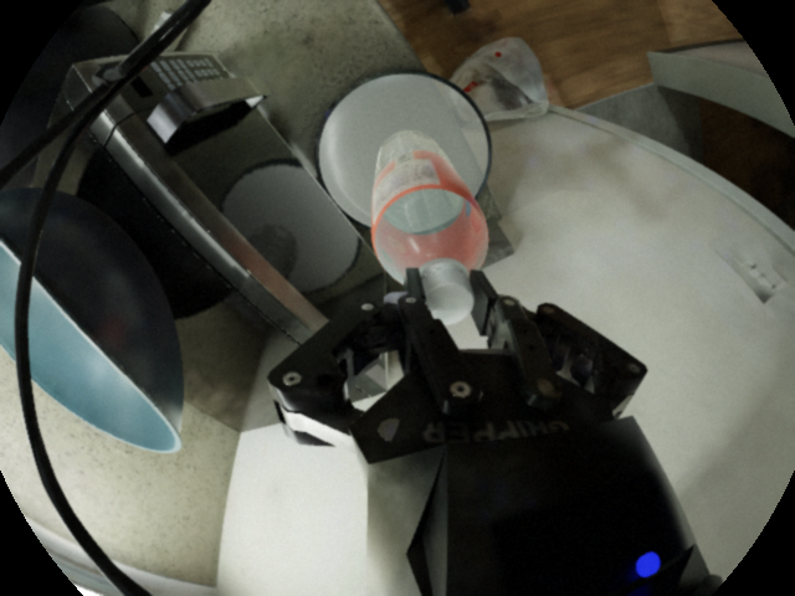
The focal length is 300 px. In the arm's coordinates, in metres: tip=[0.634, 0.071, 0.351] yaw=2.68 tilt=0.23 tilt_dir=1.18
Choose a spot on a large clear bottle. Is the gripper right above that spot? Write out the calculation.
Large clear bottle: at (430, 194)
Going straight down, the gripper lands at: (410, 160)
Offset right in the image ≈ -0.006 m, ignoring height (the point only appears right of the landing spot because of the viewpoint)
Offset up in the image ≈ 0.038 m, ignoring height (the point only appears below the landing spot because of the viewpoint)
Image right, in the arm's axes = (cos(yaw), sin(yaw)) = (cos(2.68), sin(2.68)) = (-0.895, 0.445)
Image up, in the arm's axes = (-sin(yaw), cos(yaw)) = (-0.445, -0.895)
Move = offset right × image right + offset up × image up = -0.006 × (-0.895, 0.445) + 0.038 × (-0.445, -0.895) = (-0.012, -0.037) m
New position = tip + move = (0.634, 0.071) + (-0.012, -0.037) = (0.622, 0.034) m
Length of the move = √((-0.012)² + (-0.037)²) = 0.039 m
Lined up (within 0.02 m)? 0.039 ≥ 0.02, so no
